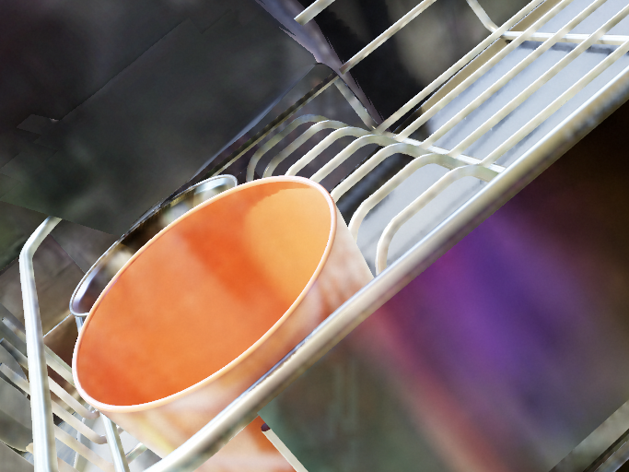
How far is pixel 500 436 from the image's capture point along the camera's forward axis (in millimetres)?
225

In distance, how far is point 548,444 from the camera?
229 mm

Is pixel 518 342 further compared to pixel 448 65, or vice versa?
pixel 448 65

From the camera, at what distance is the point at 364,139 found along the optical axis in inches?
16.50

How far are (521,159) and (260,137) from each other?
1.023ft

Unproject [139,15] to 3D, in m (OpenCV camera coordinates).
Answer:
(-0.091, -0.115, 0.510)

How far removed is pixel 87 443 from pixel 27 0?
23.0cm

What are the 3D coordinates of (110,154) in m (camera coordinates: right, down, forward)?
(-0.099, -0.040, 0.476)

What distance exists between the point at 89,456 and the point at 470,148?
0.228 metres

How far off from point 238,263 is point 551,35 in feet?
0.887

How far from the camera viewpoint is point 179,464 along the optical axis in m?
0.204

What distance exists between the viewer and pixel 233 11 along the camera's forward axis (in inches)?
19.88

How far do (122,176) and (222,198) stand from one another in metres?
0.209

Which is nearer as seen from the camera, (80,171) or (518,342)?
(518,342)

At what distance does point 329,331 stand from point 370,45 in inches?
13.37

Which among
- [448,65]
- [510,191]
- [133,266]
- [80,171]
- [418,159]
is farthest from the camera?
[448,65]

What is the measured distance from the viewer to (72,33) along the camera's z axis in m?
0.509

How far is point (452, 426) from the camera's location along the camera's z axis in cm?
22.0

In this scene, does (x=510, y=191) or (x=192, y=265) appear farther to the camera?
(x=192, y=265)

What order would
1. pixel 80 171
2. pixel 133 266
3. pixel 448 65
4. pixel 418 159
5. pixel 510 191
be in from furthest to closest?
pixel 448 65 → pixel 80 171 → pixel 418 159 → pixel 133 266 → pixel 510 191

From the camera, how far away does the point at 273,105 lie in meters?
0.465

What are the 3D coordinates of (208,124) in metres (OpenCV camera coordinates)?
(-0.051, -0.053, 0.470)

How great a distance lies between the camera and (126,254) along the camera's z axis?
457mm
